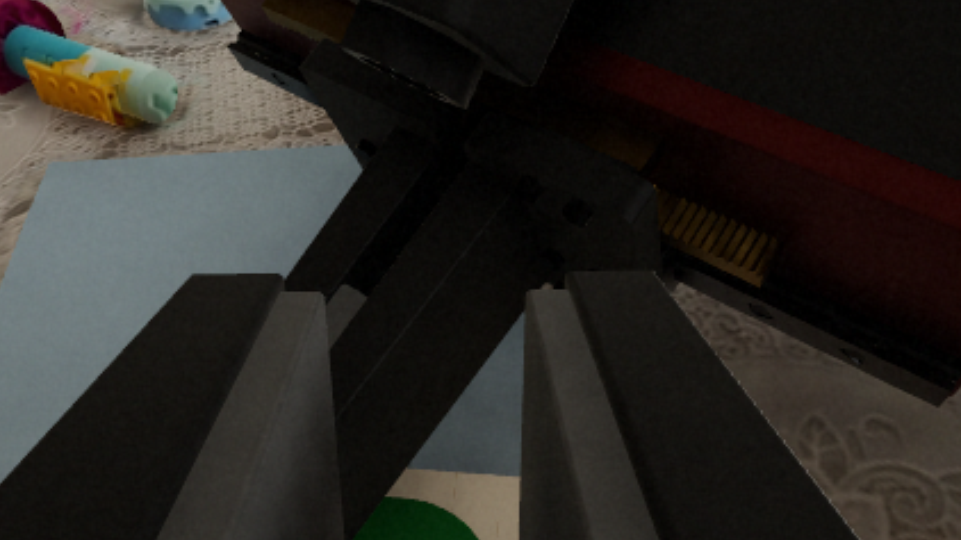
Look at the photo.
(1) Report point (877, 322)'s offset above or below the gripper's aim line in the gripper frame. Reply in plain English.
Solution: The gripper's vertical error to point (877, 322), expressed in its own frame, is 1.2 cm down.
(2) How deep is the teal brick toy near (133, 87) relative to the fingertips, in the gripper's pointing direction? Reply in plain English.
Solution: I'd say 19.3 cm.
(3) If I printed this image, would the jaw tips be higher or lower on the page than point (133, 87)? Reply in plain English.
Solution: In the image, the jaw tips appear lower than point (133, 87).
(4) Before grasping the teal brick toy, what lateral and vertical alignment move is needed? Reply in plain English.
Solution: 8.8 cm to the left and 0.1 cm up, then it's aligned.
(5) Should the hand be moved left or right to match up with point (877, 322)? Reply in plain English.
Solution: Pretty sure it's right.
